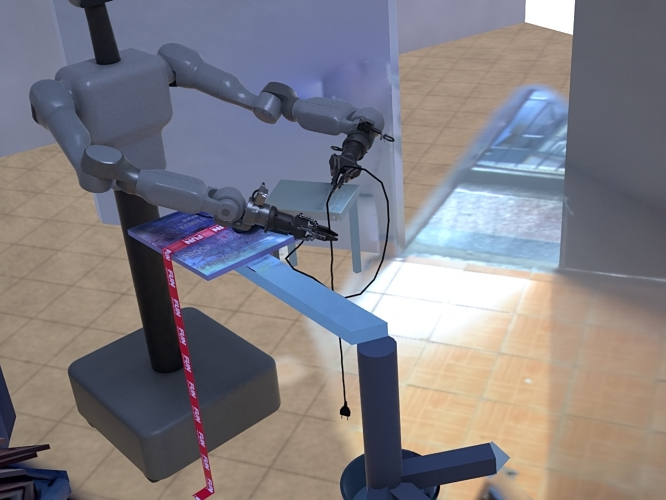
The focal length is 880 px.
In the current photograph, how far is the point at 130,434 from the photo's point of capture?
291.6 centimetres

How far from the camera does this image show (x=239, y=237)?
8.445 ft

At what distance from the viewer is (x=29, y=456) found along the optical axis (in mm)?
2718

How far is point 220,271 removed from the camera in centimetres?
241.9

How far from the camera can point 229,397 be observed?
3.022 meters

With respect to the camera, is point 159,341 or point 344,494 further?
point 159,341

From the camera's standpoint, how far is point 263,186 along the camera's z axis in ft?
7.924

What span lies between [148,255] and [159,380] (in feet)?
1.582

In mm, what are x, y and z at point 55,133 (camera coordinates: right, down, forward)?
(-764, -321, 2427)

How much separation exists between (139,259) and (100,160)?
66.9 centimetres

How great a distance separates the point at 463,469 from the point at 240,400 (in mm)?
983

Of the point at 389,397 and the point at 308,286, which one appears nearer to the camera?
the point at 389,397

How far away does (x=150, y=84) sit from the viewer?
2651mm

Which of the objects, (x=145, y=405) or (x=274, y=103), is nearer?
(x=274, y=103)

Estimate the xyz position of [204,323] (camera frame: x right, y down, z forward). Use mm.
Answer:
(-495, 282, 3394)

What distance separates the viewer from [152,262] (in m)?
2.915

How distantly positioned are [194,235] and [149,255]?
14.32 inches

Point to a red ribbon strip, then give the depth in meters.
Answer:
[210, 231], 2.613 meters
